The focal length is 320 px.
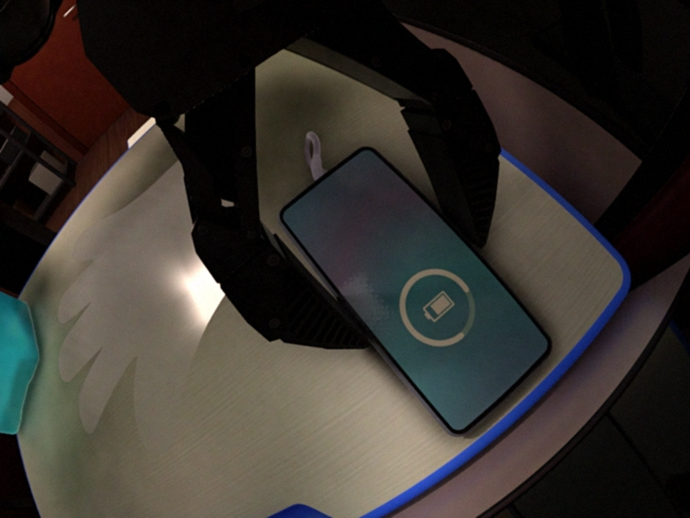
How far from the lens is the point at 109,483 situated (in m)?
0.170

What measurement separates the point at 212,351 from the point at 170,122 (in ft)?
0.520

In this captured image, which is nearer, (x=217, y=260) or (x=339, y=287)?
(x=217, y=260)

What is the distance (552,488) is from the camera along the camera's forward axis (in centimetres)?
6.1

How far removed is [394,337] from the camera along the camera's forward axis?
0.487 feet

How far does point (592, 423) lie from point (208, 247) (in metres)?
0.143

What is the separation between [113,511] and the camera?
0.159m

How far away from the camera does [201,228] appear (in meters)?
0.091

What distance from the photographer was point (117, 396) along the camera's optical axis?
19.8 centimetres

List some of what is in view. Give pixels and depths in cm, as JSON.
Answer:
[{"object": "phone", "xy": [344, 235], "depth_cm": 16.6}]

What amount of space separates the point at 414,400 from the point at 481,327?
2.04 inches

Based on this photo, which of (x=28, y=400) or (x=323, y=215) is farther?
(x=28, y=400)

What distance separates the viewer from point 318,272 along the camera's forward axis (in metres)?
0.164

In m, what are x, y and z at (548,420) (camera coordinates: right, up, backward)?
(0.094, -0.074, -0.110)

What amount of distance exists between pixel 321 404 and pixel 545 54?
227 mm

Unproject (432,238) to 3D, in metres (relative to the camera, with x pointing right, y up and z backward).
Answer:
(0.045, 0.011, -0.158)

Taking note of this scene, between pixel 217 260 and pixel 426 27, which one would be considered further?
pixel 426 27

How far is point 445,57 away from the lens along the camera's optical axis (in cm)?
9.5
